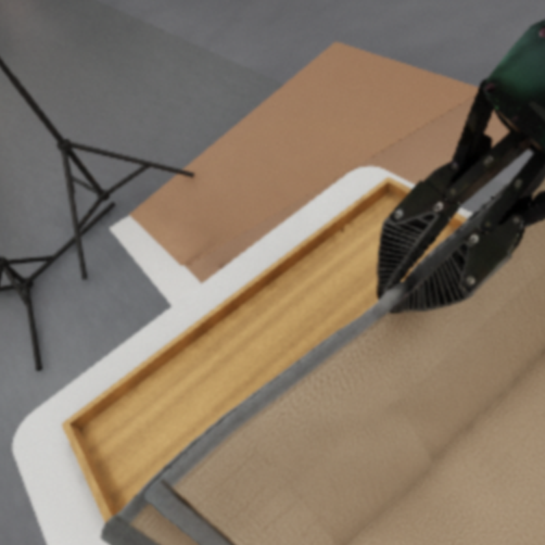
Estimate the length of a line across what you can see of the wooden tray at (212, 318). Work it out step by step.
True span: about 48.2 cm
Opposite edges: (72, 425), (389, 185)
Apparent span = sqrt((389 - 72)^2 + (425 - 185)^2) = 398 px
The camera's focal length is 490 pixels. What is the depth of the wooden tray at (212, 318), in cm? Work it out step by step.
Distance from the camera = focal length * true span / apparent span = 490 * 48.2 / 398 = 59.3 cm
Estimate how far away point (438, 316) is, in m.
0.37
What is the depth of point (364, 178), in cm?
70.9
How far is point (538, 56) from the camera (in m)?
0.25
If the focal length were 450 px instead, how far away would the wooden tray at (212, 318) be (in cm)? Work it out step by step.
Distance from the camera = focal length * true span / apparent span = 450 * 48.2 / 398 = 54.5 cm
